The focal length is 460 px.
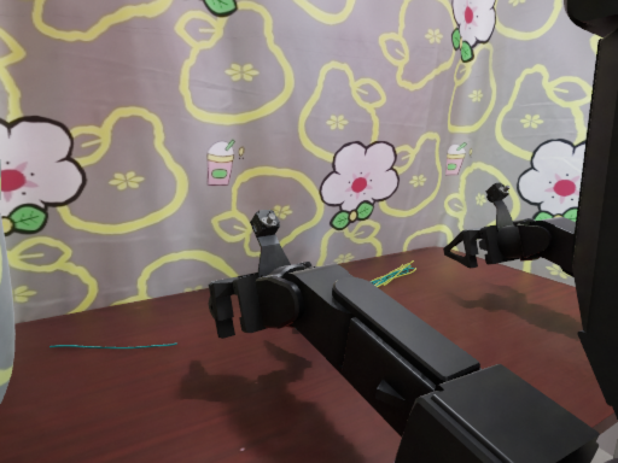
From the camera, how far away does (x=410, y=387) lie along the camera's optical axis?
1.118ft

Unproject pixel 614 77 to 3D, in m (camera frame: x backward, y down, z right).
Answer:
(-0.217, -0.073, 0.145)

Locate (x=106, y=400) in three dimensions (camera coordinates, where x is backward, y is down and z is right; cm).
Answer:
(-52.2, 19.4, -23.1)

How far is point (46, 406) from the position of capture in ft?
1.67

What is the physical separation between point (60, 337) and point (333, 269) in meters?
0.45

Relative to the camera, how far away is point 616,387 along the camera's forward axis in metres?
0.22

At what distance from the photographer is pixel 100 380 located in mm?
562

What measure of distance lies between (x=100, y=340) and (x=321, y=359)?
1.050ft

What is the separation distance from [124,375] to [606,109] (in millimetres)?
568

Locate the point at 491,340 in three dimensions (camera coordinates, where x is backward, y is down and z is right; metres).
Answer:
(-0.696, 0.166, 0.278)

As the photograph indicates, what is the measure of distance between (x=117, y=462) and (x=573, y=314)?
2.456 ft

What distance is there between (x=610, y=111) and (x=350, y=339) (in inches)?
10.14

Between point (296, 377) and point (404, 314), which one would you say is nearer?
point (404, 314)

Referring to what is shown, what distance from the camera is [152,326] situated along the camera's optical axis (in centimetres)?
70.9

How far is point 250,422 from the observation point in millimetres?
493

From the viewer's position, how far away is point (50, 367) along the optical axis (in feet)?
1.93

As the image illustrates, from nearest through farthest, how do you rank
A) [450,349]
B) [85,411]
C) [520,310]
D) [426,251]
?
[450,349], [85,411], [520,310], [426,251]

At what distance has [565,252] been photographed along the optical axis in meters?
0.69

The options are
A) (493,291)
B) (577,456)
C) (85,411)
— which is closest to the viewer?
(577,456)

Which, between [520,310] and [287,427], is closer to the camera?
[287,427]

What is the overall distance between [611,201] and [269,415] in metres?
0.41

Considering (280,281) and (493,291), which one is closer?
(280,281)

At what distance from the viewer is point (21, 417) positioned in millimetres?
489
